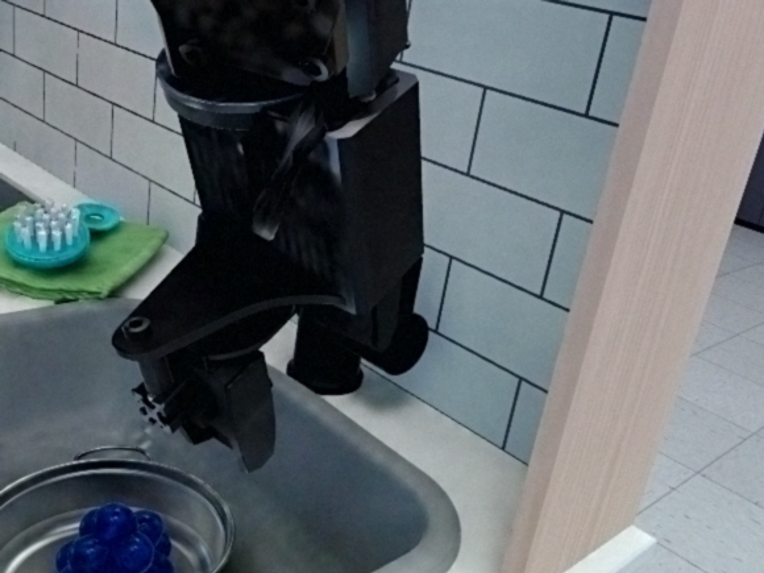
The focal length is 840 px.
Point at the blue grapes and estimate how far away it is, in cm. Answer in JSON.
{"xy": [140, 548], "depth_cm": 32.7}
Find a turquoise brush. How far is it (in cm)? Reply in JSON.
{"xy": [53, 249], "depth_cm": 43.7}
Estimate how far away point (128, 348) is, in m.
0.180
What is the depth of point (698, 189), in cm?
25.6
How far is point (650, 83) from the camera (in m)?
0.216
